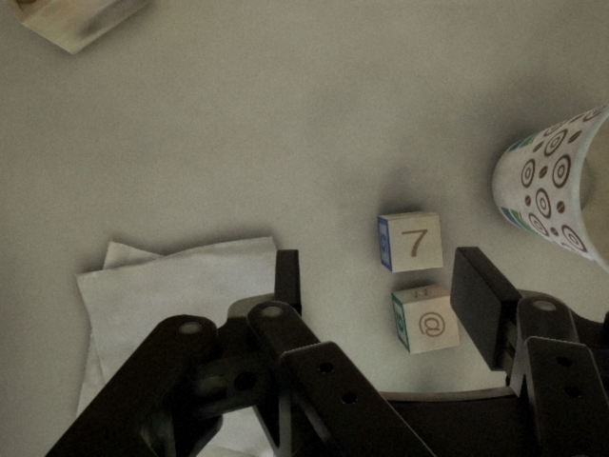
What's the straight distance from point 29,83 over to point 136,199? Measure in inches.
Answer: About 3.5 in
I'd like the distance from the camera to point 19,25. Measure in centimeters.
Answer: About 29.9 cm
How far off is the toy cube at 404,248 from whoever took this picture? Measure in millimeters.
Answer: About 292 mm
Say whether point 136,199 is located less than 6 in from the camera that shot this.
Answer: Nope
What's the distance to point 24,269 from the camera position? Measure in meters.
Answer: About 0.312 m
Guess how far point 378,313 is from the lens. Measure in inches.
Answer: About 12.8 in
